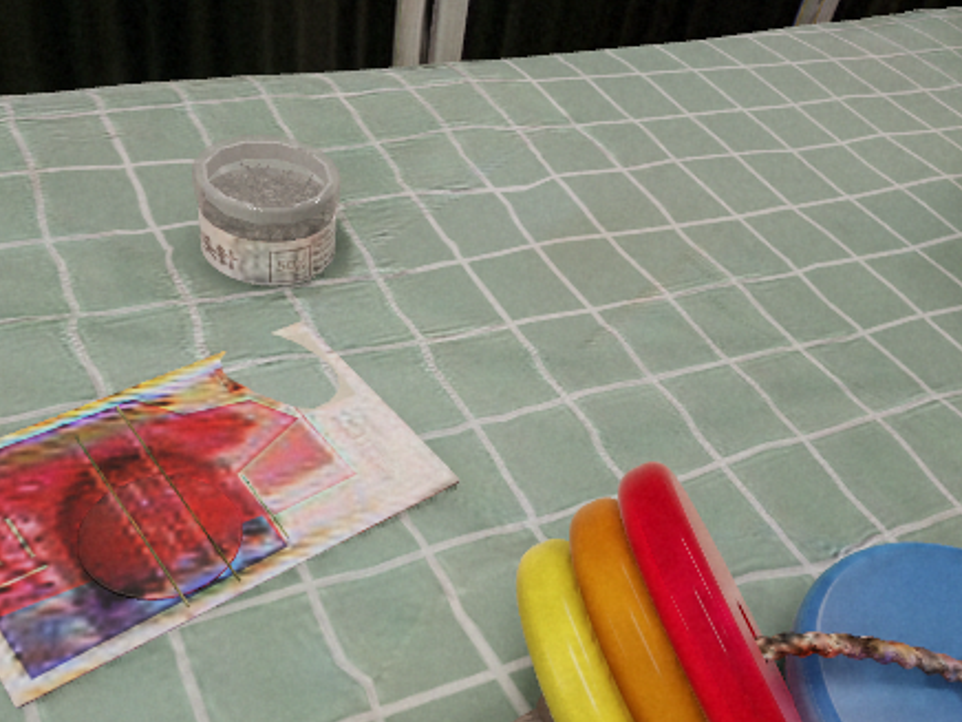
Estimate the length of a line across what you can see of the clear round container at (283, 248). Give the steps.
True span ≈ 5.1 cm
Opposite edges: (201, 243), (335, 247)
Span in the image = √((335 − 201)² + (247 − 243)²) = 134 px
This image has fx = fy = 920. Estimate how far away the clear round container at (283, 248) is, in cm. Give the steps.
Depth = focal length × true span / span in the image = 920 × 5.1 / 134 = 35.0 cm
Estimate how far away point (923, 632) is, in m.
0.255
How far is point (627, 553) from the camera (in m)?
0.201
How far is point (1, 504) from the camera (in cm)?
26.7
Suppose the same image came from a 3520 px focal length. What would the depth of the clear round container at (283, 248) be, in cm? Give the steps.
Depth = focal length × true span / span in the image = 3520 × 5.1 / 134 = 134.0 cm
